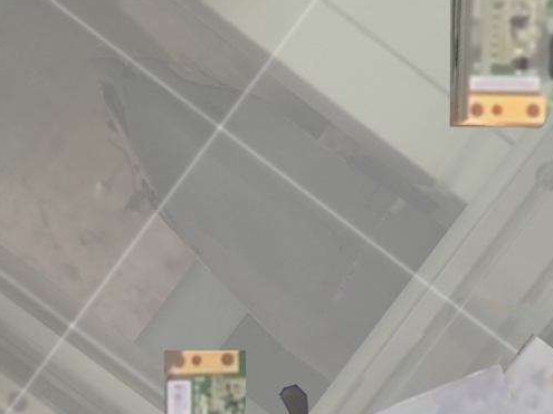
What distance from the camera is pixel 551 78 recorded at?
0.596 feet

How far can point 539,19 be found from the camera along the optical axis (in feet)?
0.60

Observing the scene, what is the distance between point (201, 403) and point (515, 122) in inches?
6.74

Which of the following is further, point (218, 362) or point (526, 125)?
point (218, 362)

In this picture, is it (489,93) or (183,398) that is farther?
(183,398)

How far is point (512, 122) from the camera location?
0.18 m

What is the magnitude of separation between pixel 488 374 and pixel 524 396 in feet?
0.06

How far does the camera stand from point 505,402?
0.614 ft

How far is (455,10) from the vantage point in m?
0.19

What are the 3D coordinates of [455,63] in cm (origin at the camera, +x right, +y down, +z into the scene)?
(7.2, -5.7, 19.1)

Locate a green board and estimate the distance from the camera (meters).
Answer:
(457,45), 0.189 meters

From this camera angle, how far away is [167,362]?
0.672 feet

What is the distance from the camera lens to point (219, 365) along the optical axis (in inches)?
7.99

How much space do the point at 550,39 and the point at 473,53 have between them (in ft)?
0.10

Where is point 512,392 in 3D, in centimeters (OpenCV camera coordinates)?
(9.8, 7.7, 19.0)

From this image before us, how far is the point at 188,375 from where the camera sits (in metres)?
0.20

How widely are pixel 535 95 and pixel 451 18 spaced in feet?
0.15
